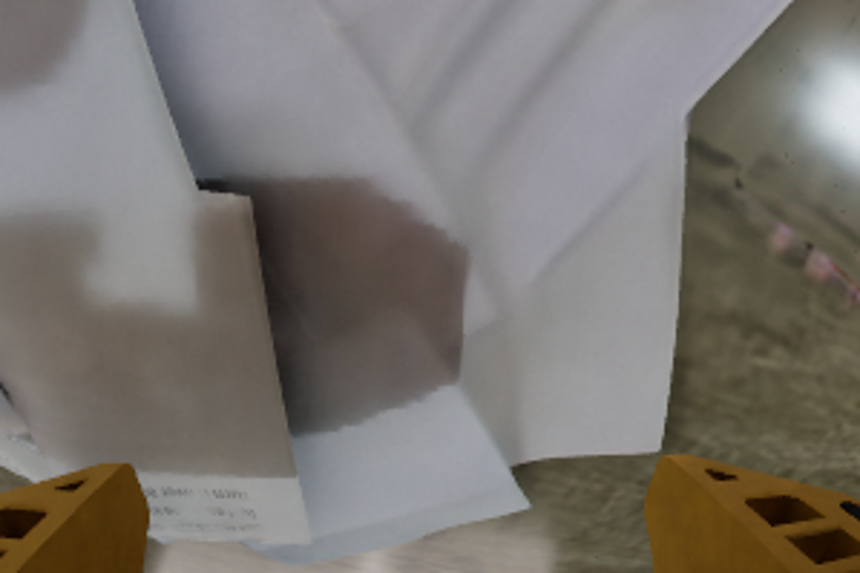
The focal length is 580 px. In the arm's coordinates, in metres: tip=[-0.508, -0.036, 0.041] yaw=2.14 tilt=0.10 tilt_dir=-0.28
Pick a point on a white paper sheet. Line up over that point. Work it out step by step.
White paper sheet: pixel (61, 277)
Spot straight below the gripper: (408, 344)
Error right in the image ≈ -0.065 m
Error up in the image ≈ 0.031 m
Image right, in the arm's axes = (cos(yaw), sin(yaw)) = (cos(2.14), sin(2.14)) = (-0.539, 0.842)
Image up, in the arm's axes = (-sin(yaw), cos(yaw)) = (-0.842, -0.539)
Move = error right · image right + error up · image up = -0.065 · (-0.539, 0.842) + 0.031 · (-0.842, -0.539) = (0.009, -0.071) m
Goal = tip + move = (-0.508, -0.036) + (0.009, -0.071) = (-0.499, -0.107) m
Distance to move = √(0.009² + (-0.071)²) = 0.072 m
Lined up to begin with (within 0.02 m)? 0.072 ≥ 0.02, so no
